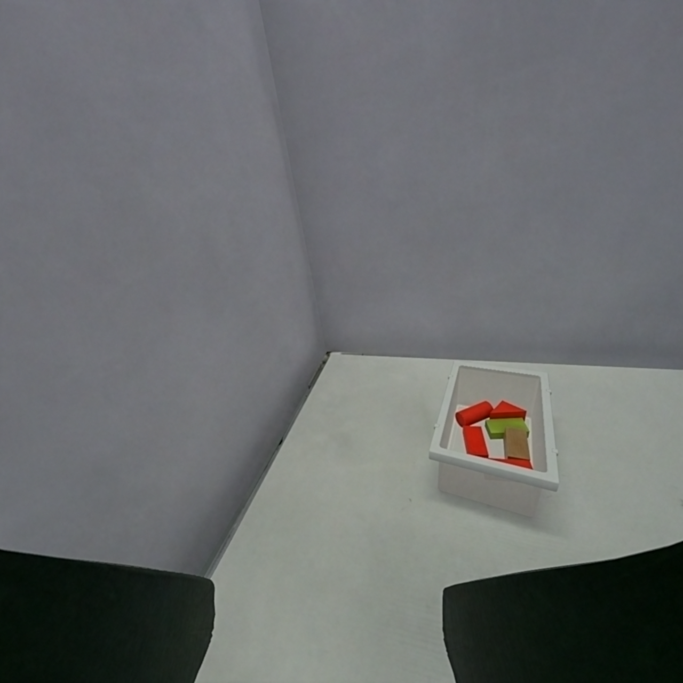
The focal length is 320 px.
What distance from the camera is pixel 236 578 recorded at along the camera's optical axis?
34.8 cm

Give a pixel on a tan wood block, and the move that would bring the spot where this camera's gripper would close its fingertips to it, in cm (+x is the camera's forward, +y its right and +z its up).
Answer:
(516,451), offset (33.1, 21.9, -8.5)

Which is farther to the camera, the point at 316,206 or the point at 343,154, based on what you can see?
the point at 316,206

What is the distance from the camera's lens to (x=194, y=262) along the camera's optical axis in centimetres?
39.0

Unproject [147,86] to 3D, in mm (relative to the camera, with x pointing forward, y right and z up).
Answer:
(322, -193, 253)

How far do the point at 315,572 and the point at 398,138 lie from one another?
61.8 centimetres

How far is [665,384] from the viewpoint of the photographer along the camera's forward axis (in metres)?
0.50

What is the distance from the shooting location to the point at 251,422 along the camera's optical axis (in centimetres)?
51.6

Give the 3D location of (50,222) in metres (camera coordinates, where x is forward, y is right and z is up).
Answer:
(0.250, -0.224, 0.092)

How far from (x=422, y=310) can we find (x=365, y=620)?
52.0cm

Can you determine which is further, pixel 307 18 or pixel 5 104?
pixel 307 18

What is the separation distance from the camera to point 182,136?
365mm

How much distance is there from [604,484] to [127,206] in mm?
595

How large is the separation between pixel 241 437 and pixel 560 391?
506 mm

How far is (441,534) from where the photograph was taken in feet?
1.17

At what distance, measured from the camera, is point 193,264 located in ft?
1.27

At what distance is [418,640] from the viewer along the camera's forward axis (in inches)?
11.23

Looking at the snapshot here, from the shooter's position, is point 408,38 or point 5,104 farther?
point 408,38

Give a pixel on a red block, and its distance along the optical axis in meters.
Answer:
(467, 415), 0.466 meters
